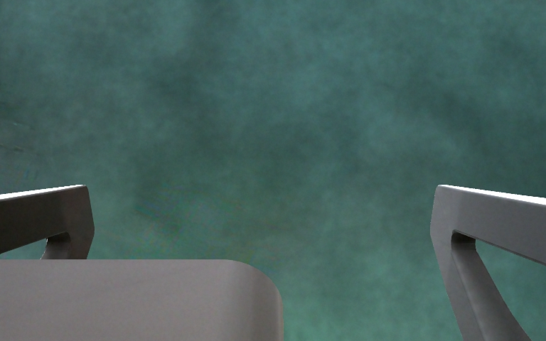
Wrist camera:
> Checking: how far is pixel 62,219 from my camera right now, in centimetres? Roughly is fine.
11 centimetres.
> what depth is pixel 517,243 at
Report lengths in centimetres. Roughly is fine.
9 centimetres.
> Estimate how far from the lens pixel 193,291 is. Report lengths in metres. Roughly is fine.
0.04 metres.
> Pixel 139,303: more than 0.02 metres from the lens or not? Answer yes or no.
Yes.
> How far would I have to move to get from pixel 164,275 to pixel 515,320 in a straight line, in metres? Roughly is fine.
0.09 metres.
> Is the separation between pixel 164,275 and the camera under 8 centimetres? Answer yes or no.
Yes.
